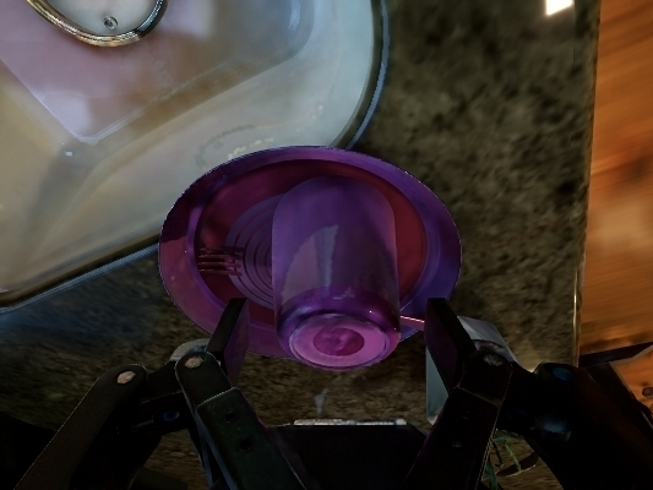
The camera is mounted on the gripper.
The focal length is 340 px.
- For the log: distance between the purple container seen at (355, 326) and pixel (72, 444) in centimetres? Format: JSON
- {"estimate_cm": 9.7}
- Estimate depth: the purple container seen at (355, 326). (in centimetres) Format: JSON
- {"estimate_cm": 14.3}
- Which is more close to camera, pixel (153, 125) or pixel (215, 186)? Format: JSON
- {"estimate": "pixel (215, 186)"}
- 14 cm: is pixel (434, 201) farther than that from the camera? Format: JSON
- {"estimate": true}
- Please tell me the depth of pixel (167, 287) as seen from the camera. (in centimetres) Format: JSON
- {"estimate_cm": 21.7}
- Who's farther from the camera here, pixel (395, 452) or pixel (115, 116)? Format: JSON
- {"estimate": "pixel (115, 116)"}
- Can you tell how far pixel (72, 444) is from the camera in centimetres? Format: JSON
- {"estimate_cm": 7.9}
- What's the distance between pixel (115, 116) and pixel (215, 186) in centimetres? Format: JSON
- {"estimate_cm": 28.5}
